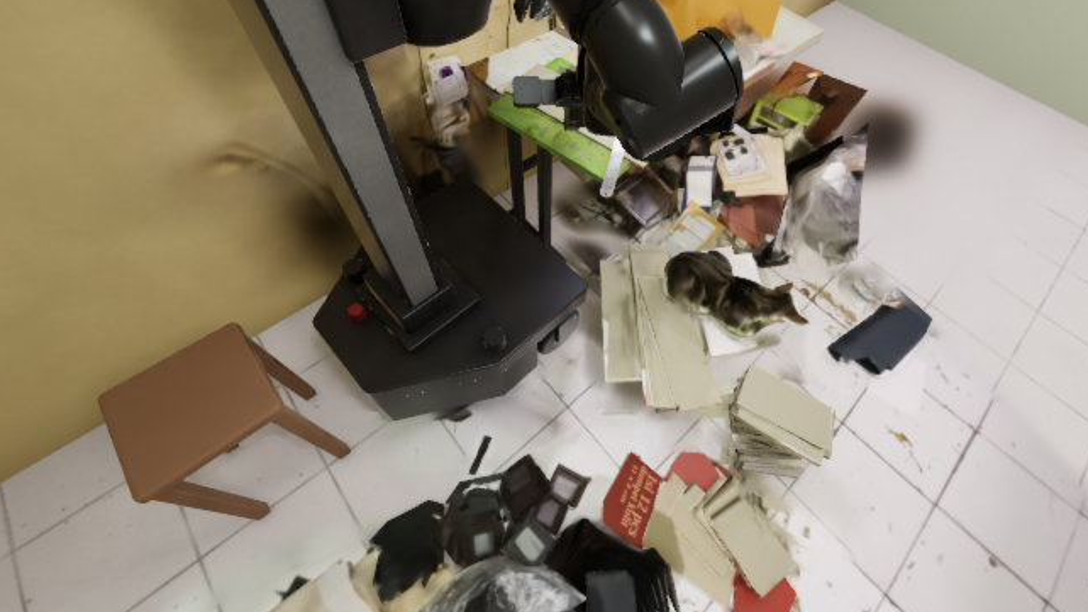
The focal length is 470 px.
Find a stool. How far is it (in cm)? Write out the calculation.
Location: (216, 394)
Edge pixels: (129, 485), (309, 385)
Size in the image = √((309 − 129)² + (485 − 385)²) = 206 px
Physical size ≈ 46.2 cm
Depth = focal length × physical size / size in the image = 470 × 46.2 / 206 = 105.4 cm
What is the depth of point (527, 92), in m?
0.783
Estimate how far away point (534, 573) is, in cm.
108.0
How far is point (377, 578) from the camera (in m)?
1.142
